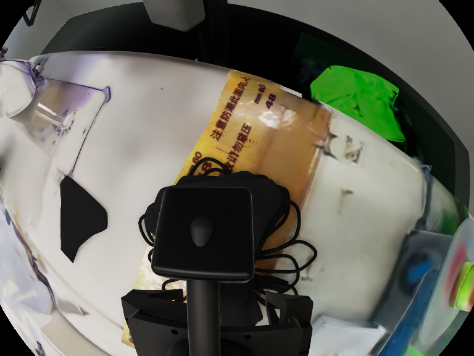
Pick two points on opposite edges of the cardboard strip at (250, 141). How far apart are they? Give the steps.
Physical span: about 17.7 cm
Endpoints: (206, 127), (318, 164)
Apparent span = sqrt((318 - 206)^2 + (164 - 127)^2) = 118 px
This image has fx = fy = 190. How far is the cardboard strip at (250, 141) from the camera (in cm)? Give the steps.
Distance from the camera = focal length * physical span / apparent span = 190 * 17.7 / 118 = 28.5 cm
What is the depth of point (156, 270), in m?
0.061
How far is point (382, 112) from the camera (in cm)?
50.5
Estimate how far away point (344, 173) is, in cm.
27.1
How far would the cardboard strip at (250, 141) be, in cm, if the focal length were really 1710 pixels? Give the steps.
Distance from the camera = focal length * physical span / apparent span = 1710 * 17.7 / 118 = 256.5 cm
